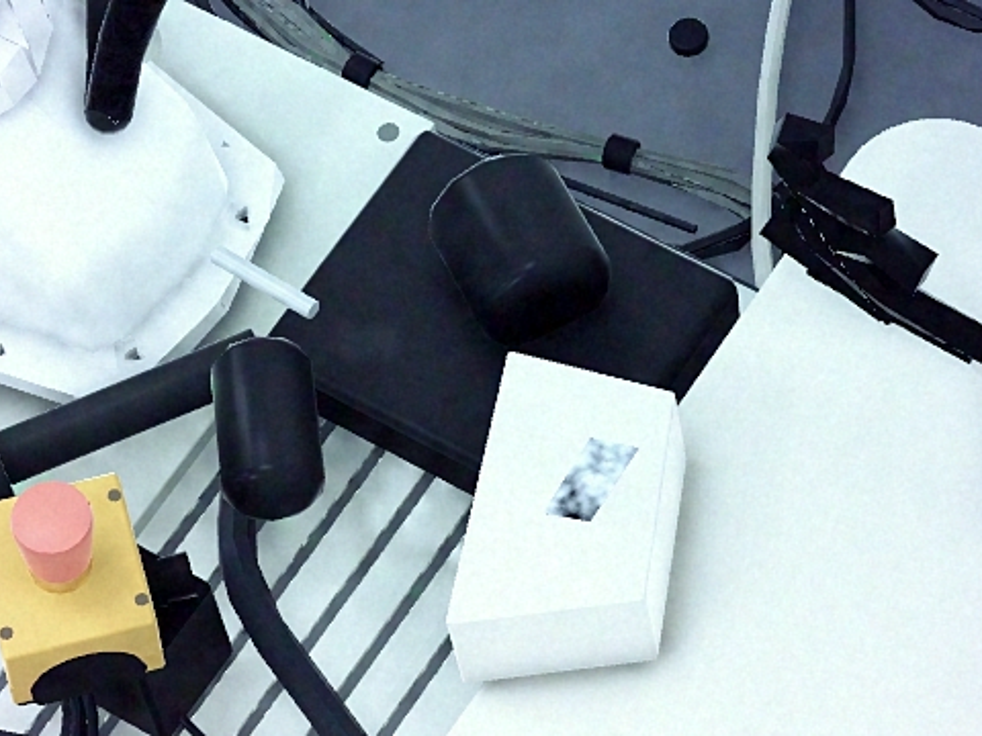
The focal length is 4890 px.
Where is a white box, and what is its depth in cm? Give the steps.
Pixel: (586, 565)
Opposite edges: (543, 672), (612, 376)
Apparent size = √((612 − 543)² + (672 − 376)²) = 304 px
Physical size ≈ 11.8 cm
Distance from the camera = focal length × physical size ÷ apparent size = 4890 × 11.8 ÷ 304 = 189.8 cm
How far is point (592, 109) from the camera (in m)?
3.022
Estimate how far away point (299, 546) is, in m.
2.004
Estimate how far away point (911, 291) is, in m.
1.916
